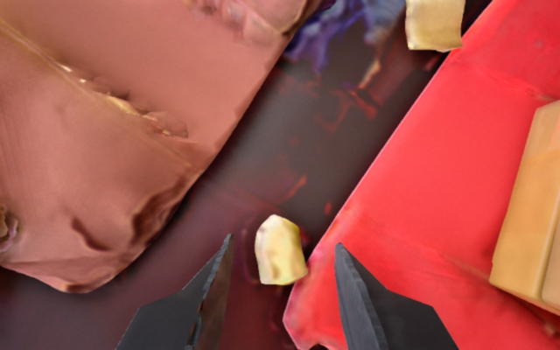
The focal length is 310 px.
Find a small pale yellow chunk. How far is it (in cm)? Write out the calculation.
Position in the image: (270, 237)
Edges: (273, 214), (285, 285)
Size in the image = sqrt((285 - 273)^2 + (285 - 214)^2) = 72 px
Real size ≈ 2.2 cm
Distance from the camera = focal length * real size / size in the image = 310 * 2.2 / 72 = 9.5 cm
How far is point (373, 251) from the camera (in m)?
0.10
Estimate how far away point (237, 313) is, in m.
0.10
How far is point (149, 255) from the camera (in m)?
0.10
